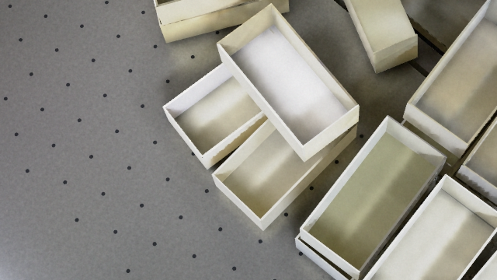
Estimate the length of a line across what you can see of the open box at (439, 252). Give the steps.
True size ≈ 7.7 cm
Edges: (404, 225), (465, 272)
Apparent size = sqrt((465 - 404)^2 + (272 - 225)^2) = 77 px
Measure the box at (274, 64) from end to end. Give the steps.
True size ≈ 16.4 cm
Edges: (242, 24), (335, 138)
Apparent size = sqrt((335 - 242)^2 + (138 - 24)^2) = 147 px
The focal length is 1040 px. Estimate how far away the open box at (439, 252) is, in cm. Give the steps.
Distance = focal length * true size / apparent size = 1040 * 7.7 / 77 = 104.0 cm
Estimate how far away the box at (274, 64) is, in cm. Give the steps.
Distance = focal length * true size / apparent size = 1040 * 16.4 / 147 = 116.0 cm
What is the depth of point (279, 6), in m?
1.235
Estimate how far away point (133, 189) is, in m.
1.205
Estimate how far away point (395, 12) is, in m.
1.159
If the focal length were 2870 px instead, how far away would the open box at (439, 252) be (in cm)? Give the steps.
Distance = focal length * true size / apparent size = 2870 * 7.7 / 77 = 287.0 cm
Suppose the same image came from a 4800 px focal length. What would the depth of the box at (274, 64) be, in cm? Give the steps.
Distance = focal length * true size / apparent size = 4800 * 16.4 / 147 = 535.5 cm
